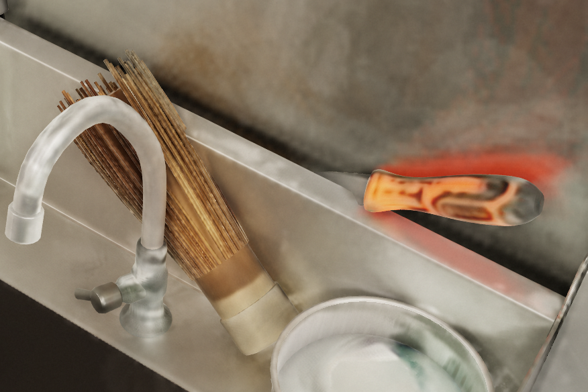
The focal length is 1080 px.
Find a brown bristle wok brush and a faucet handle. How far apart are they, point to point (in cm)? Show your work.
Brown bristle wok brush: pixel (221, 246), depth: about 85.2 cm
Faucet handle: pixel (111, 294), depth: about 86.1 cm
Gap in the image plane: about 9.6 cm
Depth gap = 86.1 - 85.2 = 0.9 cm
Total distance = sqrt(gap in the image plane^2 + depth gap^2) = sqrt(9.6^2 + 0.9^2) = 9.6 cm
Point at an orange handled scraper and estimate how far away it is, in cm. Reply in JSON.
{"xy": [511, 205], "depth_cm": 73.2}
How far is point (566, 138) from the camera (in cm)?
72.4
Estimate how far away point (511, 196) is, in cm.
73.3
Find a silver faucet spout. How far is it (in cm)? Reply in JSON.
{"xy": [106, 108], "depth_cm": 70.2}
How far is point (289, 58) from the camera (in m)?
0.817
